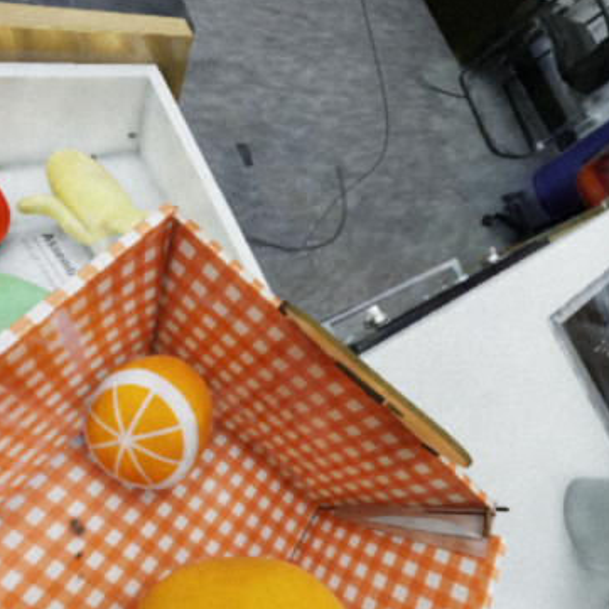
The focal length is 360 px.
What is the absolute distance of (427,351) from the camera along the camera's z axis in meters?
0.30

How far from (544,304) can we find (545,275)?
4.2cm

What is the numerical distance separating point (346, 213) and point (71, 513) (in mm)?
1596

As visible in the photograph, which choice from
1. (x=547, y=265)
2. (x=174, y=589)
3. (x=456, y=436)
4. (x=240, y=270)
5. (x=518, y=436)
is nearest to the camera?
(x=174, y=589)

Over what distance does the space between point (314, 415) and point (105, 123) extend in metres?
0.37

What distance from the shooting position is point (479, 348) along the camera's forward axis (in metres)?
0.34

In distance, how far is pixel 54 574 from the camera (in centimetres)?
13.5

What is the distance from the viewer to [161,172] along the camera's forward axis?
39.1cm

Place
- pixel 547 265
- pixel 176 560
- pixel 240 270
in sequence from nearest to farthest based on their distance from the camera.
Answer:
pixel 240 270, pixel 176 560, pixel 547 265

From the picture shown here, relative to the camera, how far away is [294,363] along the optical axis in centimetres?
13.9

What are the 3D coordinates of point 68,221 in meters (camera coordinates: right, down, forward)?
(-0.206, -0.067, 0.305)

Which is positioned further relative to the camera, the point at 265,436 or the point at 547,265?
the point at 547,265

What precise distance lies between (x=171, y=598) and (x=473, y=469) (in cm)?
27.4

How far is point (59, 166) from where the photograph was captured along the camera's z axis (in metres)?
0.31

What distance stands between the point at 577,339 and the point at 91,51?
550 mm

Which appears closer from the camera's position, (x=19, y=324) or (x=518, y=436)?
(x=19, y=324)

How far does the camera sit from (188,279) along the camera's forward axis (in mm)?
134

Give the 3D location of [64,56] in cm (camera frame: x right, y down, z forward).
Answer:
(-19.6, -19.5, 29.9)

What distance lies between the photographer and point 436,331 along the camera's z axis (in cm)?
31.6

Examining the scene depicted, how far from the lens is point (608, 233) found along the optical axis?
0.58 meters

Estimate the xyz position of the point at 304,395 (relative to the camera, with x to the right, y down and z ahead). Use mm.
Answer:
(-1, 40, 148)

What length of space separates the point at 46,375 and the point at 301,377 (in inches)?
3.51
